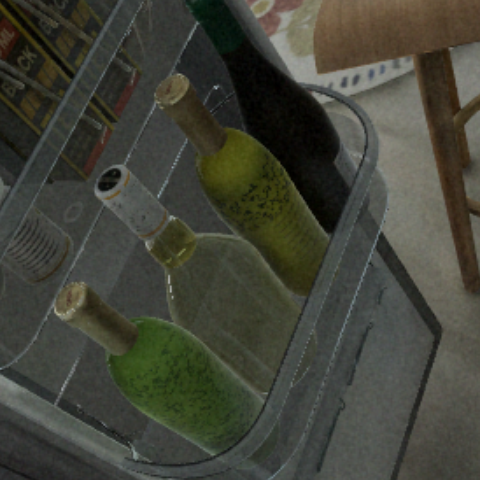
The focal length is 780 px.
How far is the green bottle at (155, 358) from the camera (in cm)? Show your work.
True size ≈ 6.6 cm
Opposite edges: (122, 394), (183, 329)
Apparent size = sqrt((183 - 122)^2 + (394 - 329)^2) = 89 px
Distance from the camera = focal length * true size / apparent size = 780 * 6.6 / 89 = 57.8 cm
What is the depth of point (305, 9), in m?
2.106
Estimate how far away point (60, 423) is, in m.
0.590
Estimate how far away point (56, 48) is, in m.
0.550
